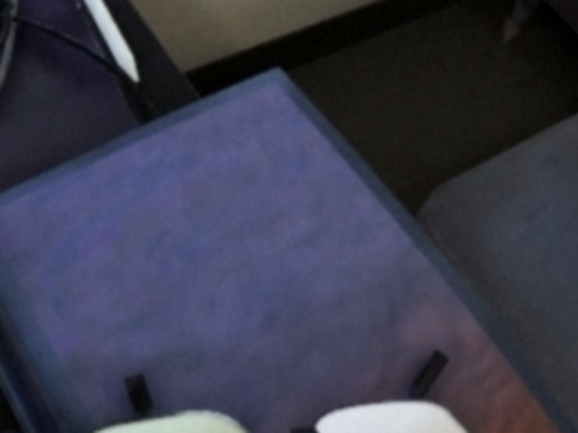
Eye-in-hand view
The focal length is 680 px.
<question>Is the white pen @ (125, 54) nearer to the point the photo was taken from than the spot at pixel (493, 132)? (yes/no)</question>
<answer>yes</answer>
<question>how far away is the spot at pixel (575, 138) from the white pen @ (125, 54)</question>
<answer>about 24.4 inches</answer>
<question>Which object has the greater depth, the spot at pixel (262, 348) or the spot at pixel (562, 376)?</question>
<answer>the spot at pixel (562, 376)</answer>
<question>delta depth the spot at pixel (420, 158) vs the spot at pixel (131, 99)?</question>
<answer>about 36.8 inches</answer>
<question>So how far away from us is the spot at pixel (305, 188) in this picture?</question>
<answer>about 10.8 inches</answer>
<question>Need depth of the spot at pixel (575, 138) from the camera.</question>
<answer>about 30.8 inches</answer>
